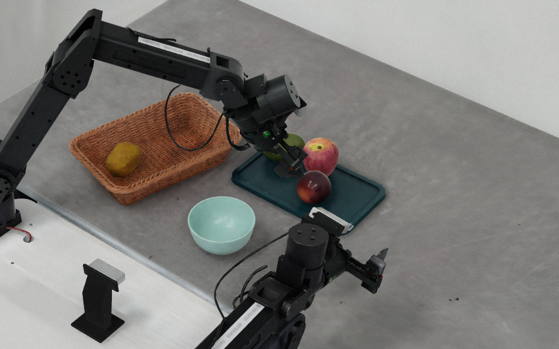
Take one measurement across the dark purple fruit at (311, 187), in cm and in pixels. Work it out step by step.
Physical size ≈ 6.4 cm
Edges: (296, 187), (331, 187)
Apparent size = 331 - 296 = 35 px
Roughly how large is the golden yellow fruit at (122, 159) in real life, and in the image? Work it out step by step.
Physical size ≈ 7.2 cm
Edges: (112, 174), (134, 144)
Apparent size = √((134 - 112)² + (174 - 144)²) = 37 px
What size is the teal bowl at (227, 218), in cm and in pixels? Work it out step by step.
Physical size ≈ 11.6 cm
Edges: (188, 225), (254, 225)
Apparent size = 254 - 188 = 66 px
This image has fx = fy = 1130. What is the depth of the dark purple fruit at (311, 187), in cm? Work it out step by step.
Depth = focal length × physical size / apparent size = 1130 × 6.4 / 35 = 206.6 cm
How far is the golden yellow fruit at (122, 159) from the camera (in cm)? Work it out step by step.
Depth = focal length × physical size / apparent size = 1130 × 7.2 / 37 = 219.9 cm
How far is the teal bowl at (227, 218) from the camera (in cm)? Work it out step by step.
Depth = focal length × physical size / apparent size = 1130 × 11.6 / 66 = 198.6 cm
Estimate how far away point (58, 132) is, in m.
2.269
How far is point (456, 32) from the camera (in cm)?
230.7
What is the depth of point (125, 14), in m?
2.959
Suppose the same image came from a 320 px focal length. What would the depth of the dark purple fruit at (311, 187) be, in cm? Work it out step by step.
Depth = focal length × physical size / apparent size = 320 × 6.4 / 35 = 58.5 cm
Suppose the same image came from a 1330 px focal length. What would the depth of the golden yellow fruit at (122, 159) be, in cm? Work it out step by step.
Depth = focal length × physical size / apparent size = 1330 × 7.2 / 37 = 258.8 cm
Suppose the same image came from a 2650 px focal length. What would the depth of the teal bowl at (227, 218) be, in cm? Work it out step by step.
Depth = focal length × physical size / apparent size = 2650 × 11.6 / 66 = 465.8 cm
